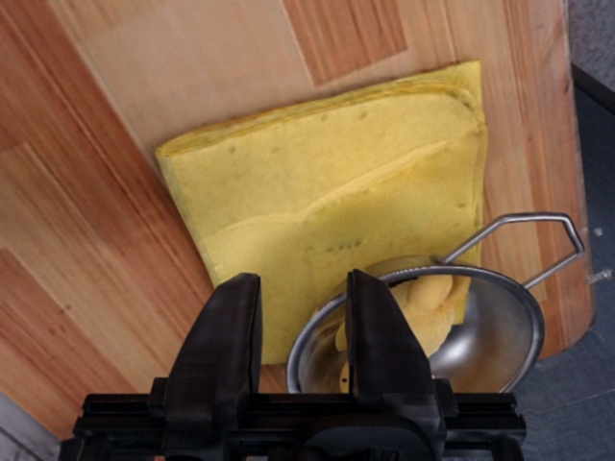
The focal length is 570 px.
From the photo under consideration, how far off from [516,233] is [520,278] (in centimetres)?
2.5

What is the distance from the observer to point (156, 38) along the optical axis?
0.538ft

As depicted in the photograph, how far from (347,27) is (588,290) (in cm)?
16.5

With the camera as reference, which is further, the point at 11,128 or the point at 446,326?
the point at 446,326

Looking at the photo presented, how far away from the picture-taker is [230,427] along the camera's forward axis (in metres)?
0.123

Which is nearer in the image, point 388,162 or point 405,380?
point 405,380

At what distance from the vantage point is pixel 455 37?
6.91 inches

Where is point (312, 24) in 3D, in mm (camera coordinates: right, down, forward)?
(2, -61, 167)

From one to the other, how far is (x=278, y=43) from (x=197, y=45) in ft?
0.078

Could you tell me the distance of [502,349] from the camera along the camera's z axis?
0.764ft

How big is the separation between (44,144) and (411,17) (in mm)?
120

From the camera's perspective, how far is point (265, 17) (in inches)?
6.48

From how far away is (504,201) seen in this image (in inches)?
8.51

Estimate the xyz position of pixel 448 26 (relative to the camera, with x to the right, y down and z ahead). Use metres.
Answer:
(0.043, -0.062, 0.173)

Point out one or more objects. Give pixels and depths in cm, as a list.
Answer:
- silver metal bowl [481, 347]: 24.1 cm

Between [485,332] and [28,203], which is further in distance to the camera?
[485,332]

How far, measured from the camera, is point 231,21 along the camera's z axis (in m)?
0.164

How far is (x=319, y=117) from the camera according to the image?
17.6 centimetres
